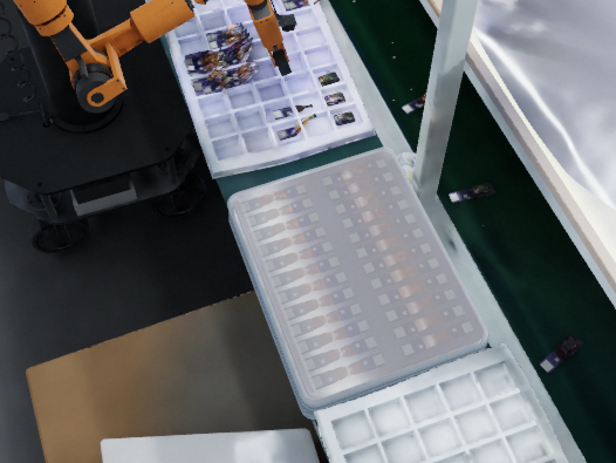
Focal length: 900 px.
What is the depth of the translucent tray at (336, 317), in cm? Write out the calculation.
True size ≈ 31.6 cm
Opposite edges: (267, 303), (438, 237)
Size in the image = √((438 − 267)² + (303 − 237)²) = 183 px
Distance from the camera = focal length × true size ÷ size in the image = 900 × 31.6 ÷ 183 = 155.4 cm
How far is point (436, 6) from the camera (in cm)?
138.0
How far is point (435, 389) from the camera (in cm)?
141.7
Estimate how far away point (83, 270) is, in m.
2.441
